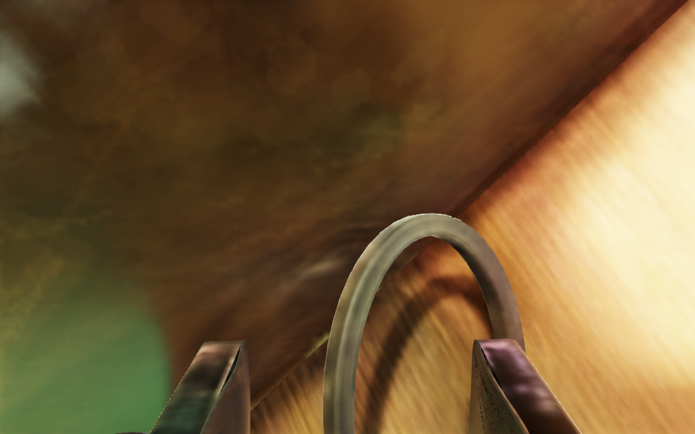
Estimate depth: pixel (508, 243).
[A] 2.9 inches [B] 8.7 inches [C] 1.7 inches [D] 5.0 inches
[D]
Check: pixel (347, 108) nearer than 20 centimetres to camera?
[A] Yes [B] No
[A]
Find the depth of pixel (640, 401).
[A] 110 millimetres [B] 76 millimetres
[A]
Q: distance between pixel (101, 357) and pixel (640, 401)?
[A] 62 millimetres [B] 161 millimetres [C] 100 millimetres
[C]
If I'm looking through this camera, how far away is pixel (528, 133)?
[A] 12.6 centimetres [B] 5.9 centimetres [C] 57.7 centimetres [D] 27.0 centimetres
[A]
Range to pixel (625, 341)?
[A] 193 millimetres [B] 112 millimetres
[B]
